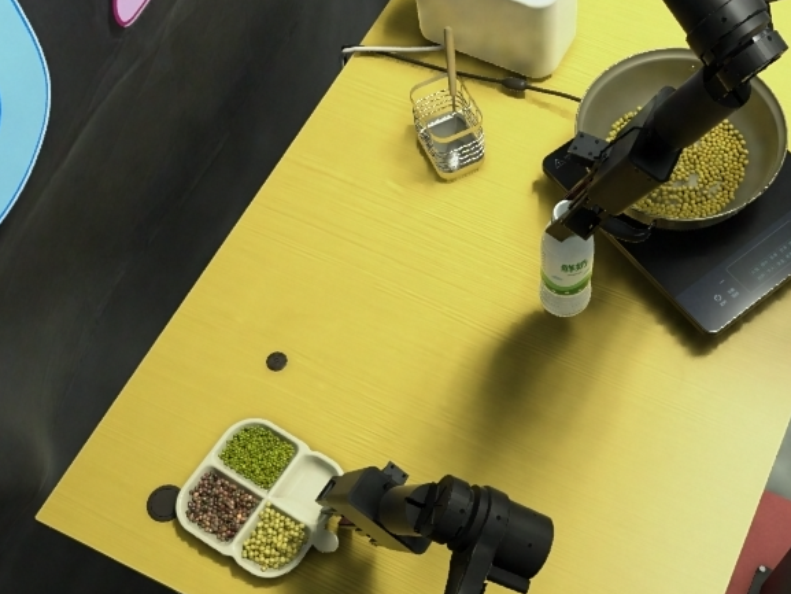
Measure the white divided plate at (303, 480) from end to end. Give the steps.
Real span ≈ 15.2 cm
Opposite edges: (233, 558), (306, 445)
Span in pixels = √((306 - 233)² + (558 - 445)²) = 135 px
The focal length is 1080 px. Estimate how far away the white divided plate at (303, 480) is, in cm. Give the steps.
Distance = focal length · real span / span in pixels = 1080 · 15.2 / 135 = 121.6 cm
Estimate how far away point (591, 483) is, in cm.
128.0
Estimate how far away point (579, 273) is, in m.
1.231
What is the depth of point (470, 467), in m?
1.292
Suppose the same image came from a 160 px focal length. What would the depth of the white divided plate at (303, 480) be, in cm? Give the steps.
Distance = focal length · real span / span in pixels = 160 · 15.2 / 135 = 18.0 cm
